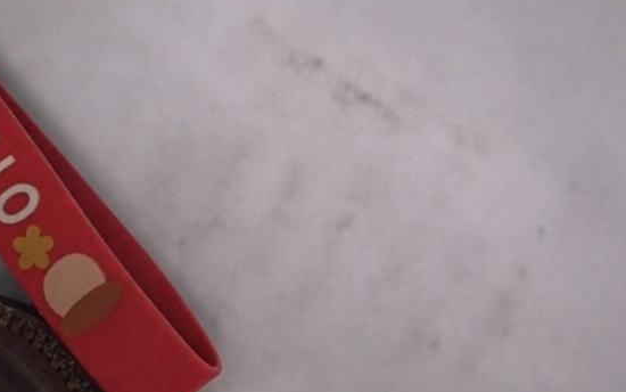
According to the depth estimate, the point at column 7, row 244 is 16.1 centimetres from the camera.
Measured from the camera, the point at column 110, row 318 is 15.8 centimetres away.
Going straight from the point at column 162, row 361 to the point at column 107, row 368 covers 1.0 centimetres.
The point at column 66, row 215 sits 15.9 centimetres from the camera.
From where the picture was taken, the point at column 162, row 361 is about 15.9 centimetres away.
